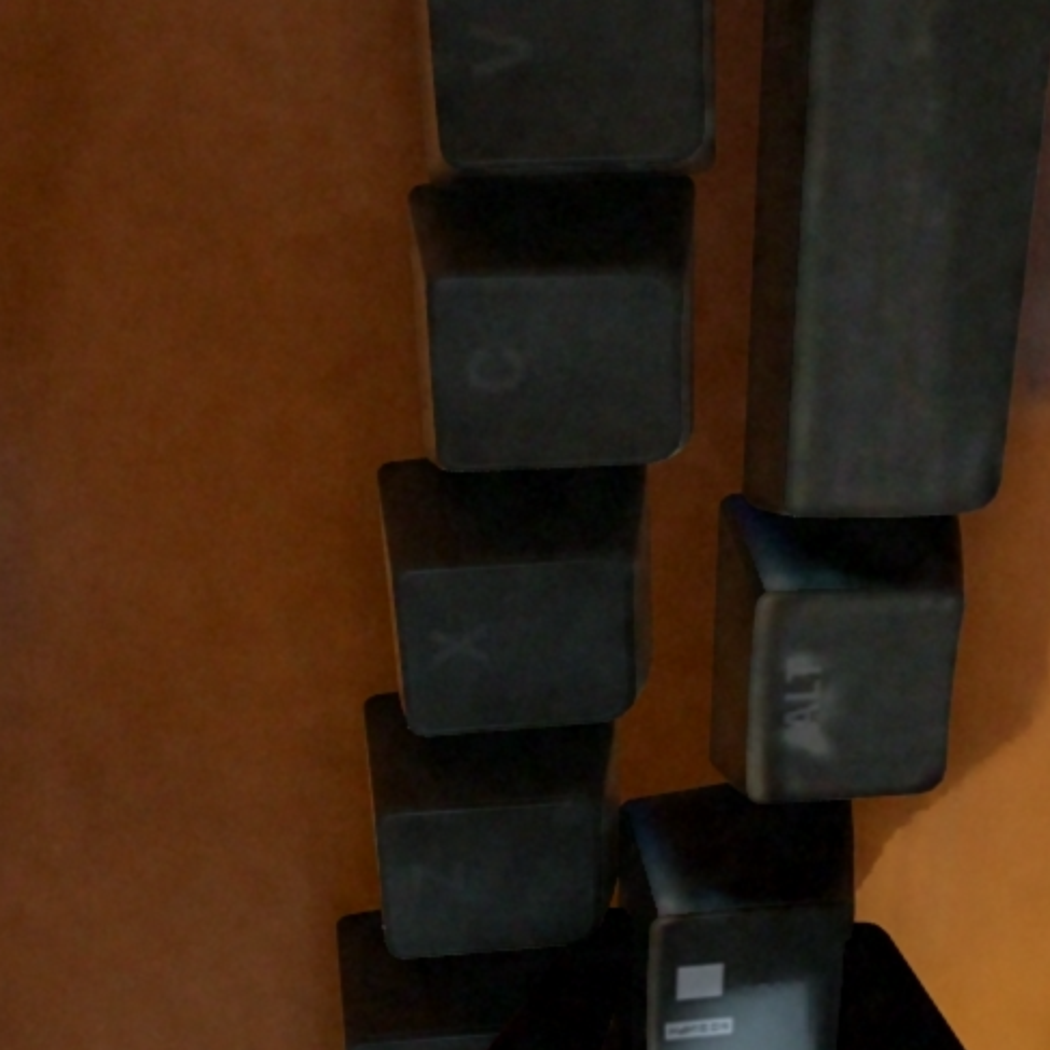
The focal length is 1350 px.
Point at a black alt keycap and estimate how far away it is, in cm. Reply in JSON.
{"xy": [811, 619], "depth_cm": 9.2}
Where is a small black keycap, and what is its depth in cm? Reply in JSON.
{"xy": [503, 628], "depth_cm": 8.5}
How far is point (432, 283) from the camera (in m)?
0.076
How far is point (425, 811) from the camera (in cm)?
8.8
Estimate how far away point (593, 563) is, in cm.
8.4
